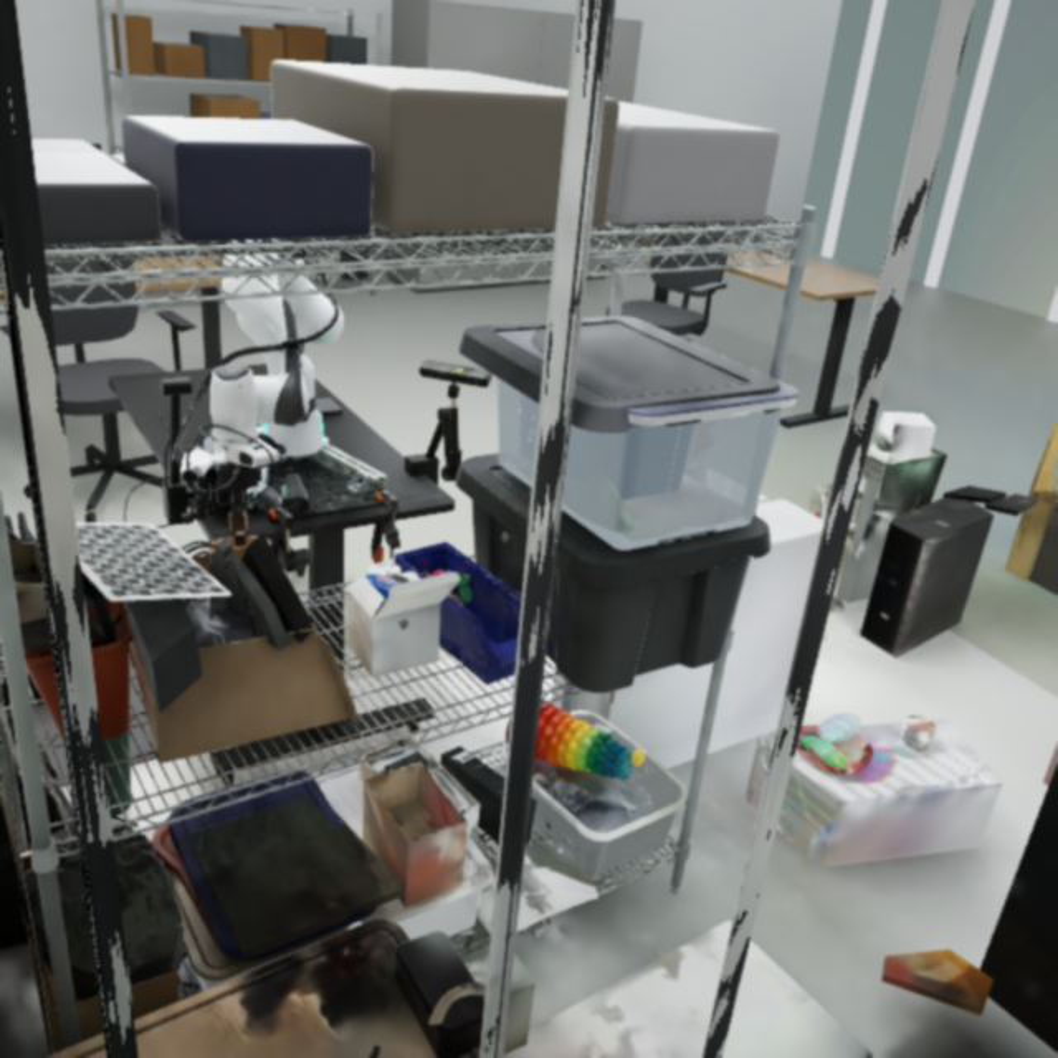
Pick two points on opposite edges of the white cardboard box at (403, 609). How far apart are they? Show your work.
Real size ≈ 18.6 cm
Edge pixels: (403, 572), (405, 669)
Size in pixels = √((405 − 403)² + (669 − 572)²) = 97 px
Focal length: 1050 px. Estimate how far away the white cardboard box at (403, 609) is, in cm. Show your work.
Depth = focal length × real size / size in pixels = 1050 × 18.6 / 97 = 201.3 cm
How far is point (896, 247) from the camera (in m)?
1.14
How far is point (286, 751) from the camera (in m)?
2.75
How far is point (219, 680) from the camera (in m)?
1.69
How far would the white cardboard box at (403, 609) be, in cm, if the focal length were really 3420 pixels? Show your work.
Depth = focal length × real size / size in pixels = 3420 × 18.6 / 97 = 655.8 cm
